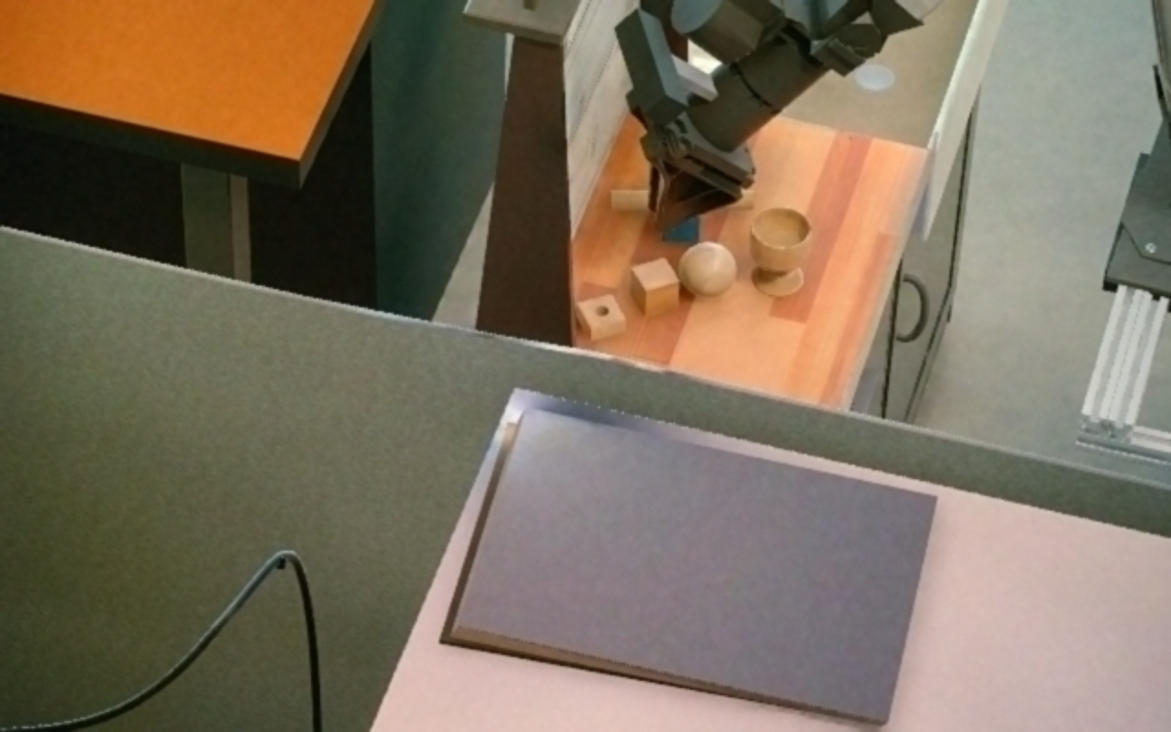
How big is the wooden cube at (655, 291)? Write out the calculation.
Actual span ≈ 4.0 cm
Edge pixels: (647, 263), (661, 312)
Span in the image = √((661 - 647)² + (312 - 263)²) = 51 px
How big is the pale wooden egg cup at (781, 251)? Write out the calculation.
Actual span ≈ 7.0 cm
Edge pixels: (781, 207), (781, 296)
Span in the image = 296 - 207 = 89 px
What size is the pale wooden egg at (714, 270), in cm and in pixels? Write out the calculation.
Actual span ≈ 4.4 cm
Edge pixels: (679, 270), (735, 270)
Span in the image = 735 - 679 = 56 px
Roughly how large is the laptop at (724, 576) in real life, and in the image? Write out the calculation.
Actual span ≈ 30.9 cm
Edge pixels: (475, 523), (910, 617)
Span in the image = √((910 - 475)² + (617 - 523)²) = 445 px
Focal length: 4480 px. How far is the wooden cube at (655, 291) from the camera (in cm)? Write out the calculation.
Depth = focal length × actual span / span in the image = 4480 × 4.0 / 51 = 351.4 cm
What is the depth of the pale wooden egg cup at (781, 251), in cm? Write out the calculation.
Depth = focal length × actual span / span in the image = 4480 × 7.0 / 89 = 352.4 cm
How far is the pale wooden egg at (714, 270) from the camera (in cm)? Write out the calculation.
Depth = focal length × actual span / span in the image = 4480 × 4.4 / 56 = 352.0 cm
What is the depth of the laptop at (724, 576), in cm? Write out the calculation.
Depth = focal length × actual span / span in the image = 4480 × 30.9 / 445 = 311.1 cm
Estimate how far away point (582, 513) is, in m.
3.12
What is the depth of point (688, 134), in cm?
334.3
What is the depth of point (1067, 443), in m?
4.16
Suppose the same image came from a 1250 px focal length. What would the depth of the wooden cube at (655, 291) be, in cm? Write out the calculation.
Depth = focal length × actual span / span in the image = 1250 × 4.0 / 51 = 98.0 cm
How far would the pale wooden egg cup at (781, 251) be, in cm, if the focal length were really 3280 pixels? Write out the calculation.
Depth = focal length × actual span / span in the image = 3280 × 7.0 / 89 = 258.0 cm
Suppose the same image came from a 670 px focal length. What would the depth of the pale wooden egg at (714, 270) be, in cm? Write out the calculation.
Depth = focal length × actual span / span in the image = 670 × 4.4 / 56 = 52.6 cm
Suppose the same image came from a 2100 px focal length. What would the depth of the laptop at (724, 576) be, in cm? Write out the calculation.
Depth = focal length × actual span / span in the image = 2100 × 30.9 / 445 = 145.8 cm
